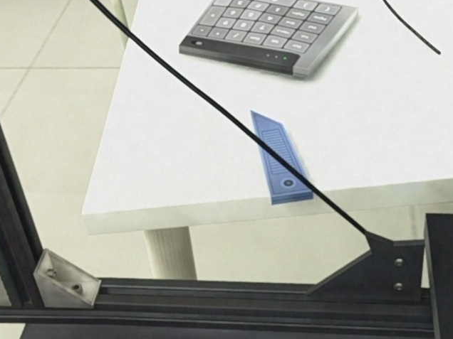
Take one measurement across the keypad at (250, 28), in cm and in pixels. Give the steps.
True span ≈ 13.9 cm
Edges: (198, 19), (336, 43)
Span in the image = √((336 - 198)² + (43 - 19)²) = 140 px
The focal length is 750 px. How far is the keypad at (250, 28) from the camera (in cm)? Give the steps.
Depth = focal length · true span / span in the image = 750 · 13.9 / 140 = 74.5 cm
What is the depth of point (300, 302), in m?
0.41
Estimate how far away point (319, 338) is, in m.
0.42
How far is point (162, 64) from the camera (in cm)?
34.8
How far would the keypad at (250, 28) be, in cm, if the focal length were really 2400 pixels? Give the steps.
Depth = focal length · true span / span in the image = 2400 · 13.9 / 140 = 238.3 cm
